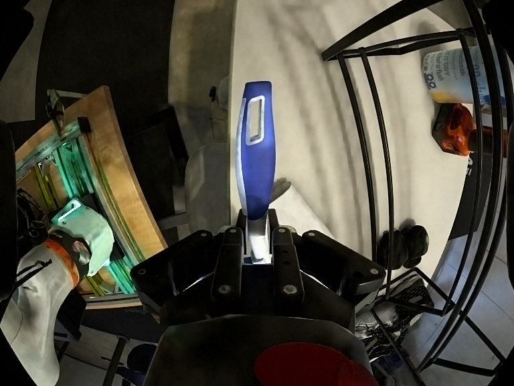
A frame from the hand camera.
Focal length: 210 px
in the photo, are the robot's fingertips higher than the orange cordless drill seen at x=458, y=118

no

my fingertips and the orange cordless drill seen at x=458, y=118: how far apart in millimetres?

424

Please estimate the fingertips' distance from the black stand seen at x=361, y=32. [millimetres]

220

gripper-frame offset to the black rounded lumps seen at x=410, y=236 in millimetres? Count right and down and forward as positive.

[309, 112, 132]

